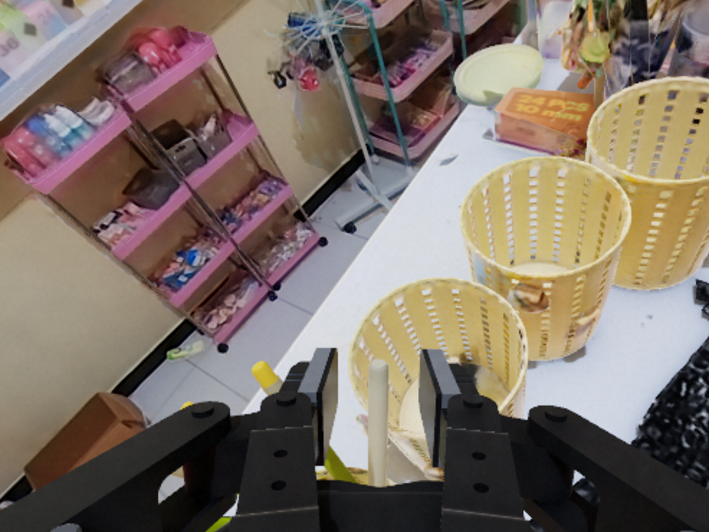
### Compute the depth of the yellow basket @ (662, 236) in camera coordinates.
25.4 centimeters

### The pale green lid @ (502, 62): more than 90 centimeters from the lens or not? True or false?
false

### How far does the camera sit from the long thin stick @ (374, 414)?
16.3 centimeters

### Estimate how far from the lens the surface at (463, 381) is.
13.2 centimeters

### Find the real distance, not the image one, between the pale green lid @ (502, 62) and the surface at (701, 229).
29.9 centimeters

